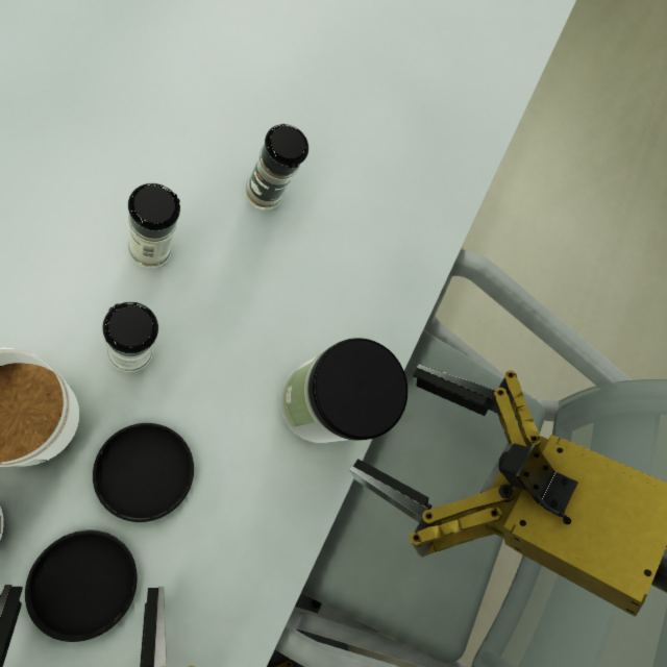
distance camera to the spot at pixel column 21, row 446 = 457 mm
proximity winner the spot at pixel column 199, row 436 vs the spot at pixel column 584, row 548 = The spot at pixel column 584, row 548
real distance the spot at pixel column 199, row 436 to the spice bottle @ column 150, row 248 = 180 mm
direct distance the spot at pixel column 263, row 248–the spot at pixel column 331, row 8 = 326 mm
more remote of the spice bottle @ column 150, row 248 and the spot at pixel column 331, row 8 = The spot at pixel column 331, row 8
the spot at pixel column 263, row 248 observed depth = 614 mm
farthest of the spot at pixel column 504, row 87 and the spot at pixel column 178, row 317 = The spot at pixel column 504, row 87
